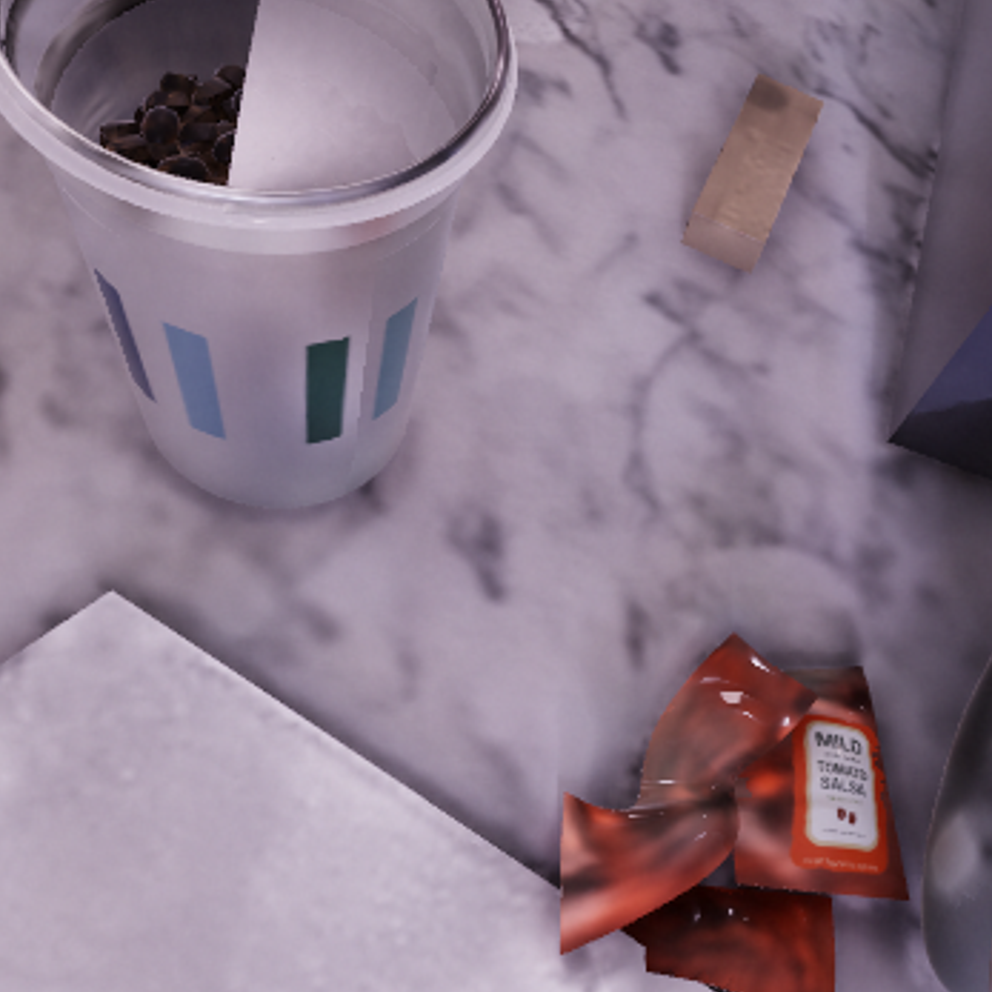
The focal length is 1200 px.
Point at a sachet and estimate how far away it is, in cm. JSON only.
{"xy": [707, 733], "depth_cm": 30.4}
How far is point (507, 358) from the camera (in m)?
0.36
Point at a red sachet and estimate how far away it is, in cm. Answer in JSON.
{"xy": [819, 844], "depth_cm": 29.7}
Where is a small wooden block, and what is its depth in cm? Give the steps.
Location: (750, 158)
Opposite edges: (717, 157), (788, 188)
Size in the image = √((788 − 717)² + (188 − 157)²) = 77 px
Actual size ≈ 2.5 cm
Depth = focal length × actual size ÷ size in the image = 1200 × 2.5 ÷ 77 = 39.0 cm
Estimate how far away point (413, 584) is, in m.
0.32
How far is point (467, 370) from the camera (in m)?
0.35
